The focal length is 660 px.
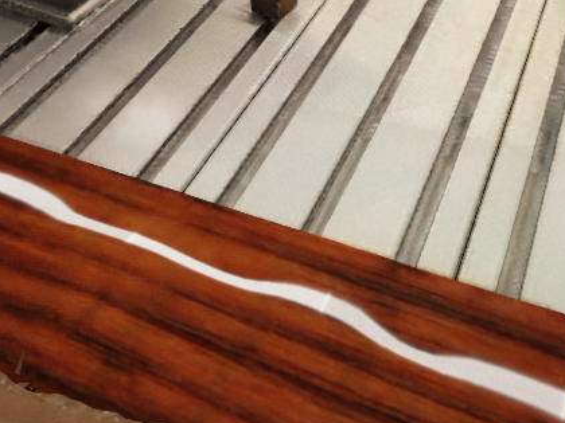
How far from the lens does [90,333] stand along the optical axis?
0.241 metres

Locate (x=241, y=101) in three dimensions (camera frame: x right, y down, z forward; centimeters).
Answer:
(-2.1, -5.5, 32.9)

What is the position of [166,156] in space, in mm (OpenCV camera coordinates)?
(-57, -27, 319)

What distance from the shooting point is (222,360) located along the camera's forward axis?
0.765 ft

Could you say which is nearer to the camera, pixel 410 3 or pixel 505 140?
pixel 505 140

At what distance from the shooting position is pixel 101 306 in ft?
0.815

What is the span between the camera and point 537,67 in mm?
343

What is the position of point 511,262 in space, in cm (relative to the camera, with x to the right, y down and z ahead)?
(9.5, 2.1, 27.5)

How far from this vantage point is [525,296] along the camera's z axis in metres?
0.250

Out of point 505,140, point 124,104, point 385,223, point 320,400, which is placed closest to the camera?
point 320,400

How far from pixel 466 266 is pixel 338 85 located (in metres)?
0.123

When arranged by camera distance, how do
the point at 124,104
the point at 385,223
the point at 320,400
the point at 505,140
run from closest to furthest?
the point at 320,400
the point at 385,223
the point at 505,140
the point at 124,104

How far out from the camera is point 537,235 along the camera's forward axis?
269mm

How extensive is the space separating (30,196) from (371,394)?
0.550 feet

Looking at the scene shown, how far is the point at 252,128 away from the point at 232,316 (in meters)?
0.106

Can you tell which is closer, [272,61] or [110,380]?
[110,380]

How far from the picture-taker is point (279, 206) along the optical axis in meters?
0.282

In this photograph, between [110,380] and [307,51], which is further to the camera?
[307,51]

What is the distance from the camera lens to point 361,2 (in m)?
0.409

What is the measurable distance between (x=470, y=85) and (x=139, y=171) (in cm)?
18.2

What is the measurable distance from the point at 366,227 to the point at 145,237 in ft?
0.298

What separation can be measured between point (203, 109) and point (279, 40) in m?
0.061

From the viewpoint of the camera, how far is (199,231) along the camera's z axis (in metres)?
0.272
